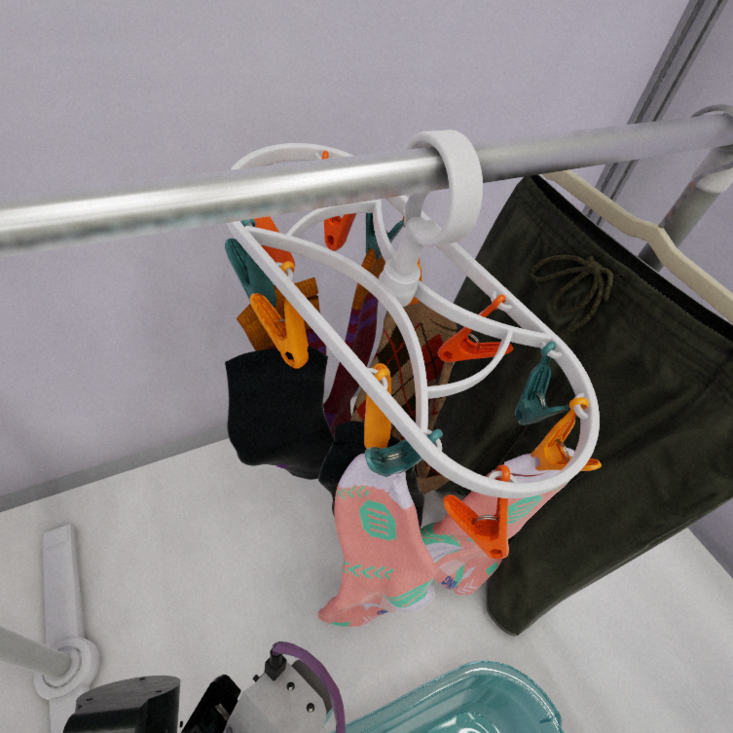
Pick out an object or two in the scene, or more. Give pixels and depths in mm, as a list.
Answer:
- cream trouser hanger [689,275]: 336 mm
- pink sock [388,517]: 338 mm
- black sock [258,399]: 359 mm
- metal clothes rail [348,178]: 194 mm
- white clip hanger [263,259]: 281 mm

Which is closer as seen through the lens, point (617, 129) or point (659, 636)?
point (617, 129)

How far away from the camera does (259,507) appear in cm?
69.4

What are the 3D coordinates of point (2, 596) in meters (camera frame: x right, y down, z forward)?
(-0.471, 0.297, 0.589)

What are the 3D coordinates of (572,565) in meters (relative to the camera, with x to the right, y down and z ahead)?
(0.228, 0.219, 0.502)

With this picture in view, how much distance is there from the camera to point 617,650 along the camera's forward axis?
0.614 m

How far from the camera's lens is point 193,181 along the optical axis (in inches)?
6.76

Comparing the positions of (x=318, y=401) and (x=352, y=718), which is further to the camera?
(x=352, y=718)

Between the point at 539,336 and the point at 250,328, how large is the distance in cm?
20.9

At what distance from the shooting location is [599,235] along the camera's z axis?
42.0cm

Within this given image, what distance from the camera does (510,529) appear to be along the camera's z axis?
40.5cm

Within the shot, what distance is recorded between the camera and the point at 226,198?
17.6 cm

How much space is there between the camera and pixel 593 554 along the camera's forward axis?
477mm

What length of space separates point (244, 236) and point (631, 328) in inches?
13.00

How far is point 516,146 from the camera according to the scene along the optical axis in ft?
0.740

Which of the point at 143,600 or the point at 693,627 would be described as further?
the point at 693,627

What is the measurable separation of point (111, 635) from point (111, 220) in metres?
0.611

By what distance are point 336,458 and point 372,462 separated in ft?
0.328
